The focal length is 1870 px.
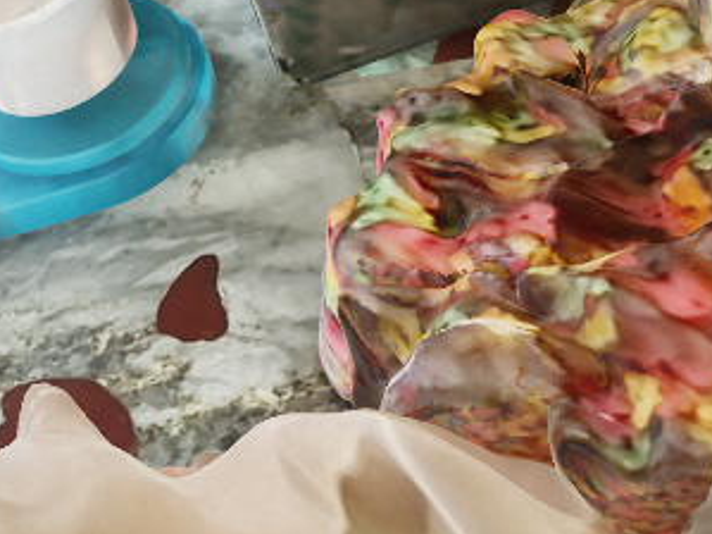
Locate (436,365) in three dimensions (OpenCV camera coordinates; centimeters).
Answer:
(3.3, 4.0, 75.8)

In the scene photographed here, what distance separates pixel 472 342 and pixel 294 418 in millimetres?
114

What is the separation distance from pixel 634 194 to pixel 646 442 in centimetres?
12.0

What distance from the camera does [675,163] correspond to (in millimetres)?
795

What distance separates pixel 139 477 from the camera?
0.604 m

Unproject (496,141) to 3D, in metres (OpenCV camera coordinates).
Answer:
(0.062, -0.055, 0.826)

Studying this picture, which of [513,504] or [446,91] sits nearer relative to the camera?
[513,504]

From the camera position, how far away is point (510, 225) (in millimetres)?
796

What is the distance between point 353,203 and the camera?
0.825 m

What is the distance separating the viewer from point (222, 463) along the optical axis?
2.124 ft

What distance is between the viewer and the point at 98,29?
943 millimetres

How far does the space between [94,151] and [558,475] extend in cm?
35.9

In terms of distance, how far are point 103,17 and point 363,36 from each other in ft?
0.482

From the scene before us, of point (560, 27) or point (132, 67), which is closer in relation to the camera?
point (560, 27)

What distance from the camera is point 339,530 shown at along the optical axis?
63.9 cm

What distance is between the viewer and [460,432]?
767mm
